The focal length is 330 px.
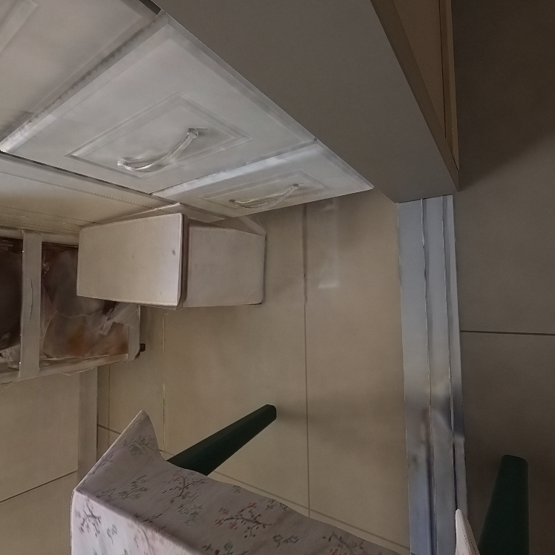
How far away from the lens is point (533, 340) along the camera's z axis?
1.695 feet

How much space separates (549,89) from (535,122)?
0.158ft

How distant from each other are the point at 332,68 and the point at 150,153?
0.243m

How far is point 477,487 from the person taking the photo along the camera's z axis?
54.7cm

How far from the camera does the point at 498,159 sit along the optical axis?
1.807 ft

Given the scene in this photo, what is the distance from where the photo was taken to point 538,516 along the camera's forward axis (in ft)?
1.655

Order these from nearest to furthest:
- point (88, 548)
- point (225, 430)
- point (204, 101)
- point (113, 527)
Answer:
1. point (204, 101)
2. point (113, 527)
3. point (88, 548)
4. point (225, 430)

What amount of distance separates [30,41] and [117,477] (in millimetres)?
484

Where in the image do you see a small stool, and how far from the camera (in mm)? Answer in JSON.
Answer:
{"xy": [188, 259], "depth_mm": 601}

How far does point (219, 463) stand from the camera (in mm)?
579

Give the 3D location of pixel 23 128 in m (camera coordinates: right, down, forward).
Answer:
(-0.273, -0.159, 0.346)

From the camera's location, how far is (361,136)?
14.49 inches

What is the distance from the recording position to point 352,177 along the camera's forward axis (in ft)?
1.659

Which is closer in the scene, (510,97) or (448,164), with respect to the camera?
(448,164)

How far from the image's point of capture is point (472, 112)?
57.4 cm

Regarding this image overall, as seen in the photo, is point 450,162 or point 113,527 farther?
point 450,162

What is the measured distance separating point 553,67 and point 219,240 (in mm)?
599

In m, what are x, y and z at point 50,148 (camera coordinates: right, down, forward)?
(-0.268, -0.151, 0.380)
